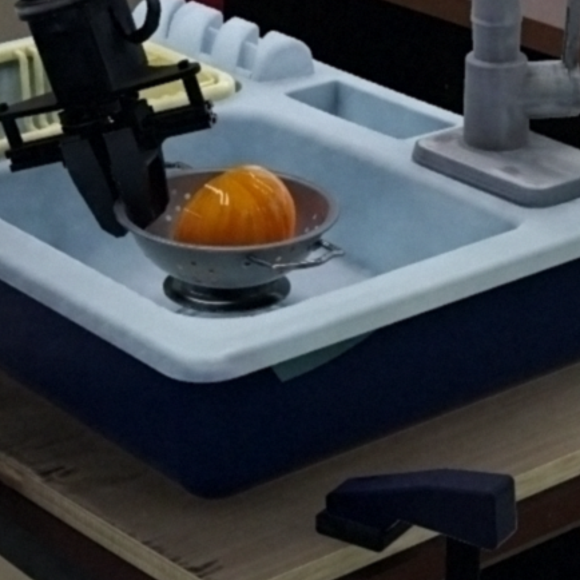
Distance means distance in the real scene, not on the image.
The Euclidean distance from the spot at (525, 358) to the spot at (214, 108) measures 218 mm.
The spot at (365, 253) appears at a camera distance of 1092 mm.
The actual distance between the spot at (397, 206) and the spot at (555, 175) is close to 83 mm.
Measured from the camera, the spot at (397, 206) is 1065 mm away.
The camera is separated from the spot at (555, 175) by 1019 mm.
In camera coordinates, the spot at (214, 108) has a depth of 1128 mm.
distance from the spot at (18, 366) to the spot at (365, 253) is roughly 182 mm
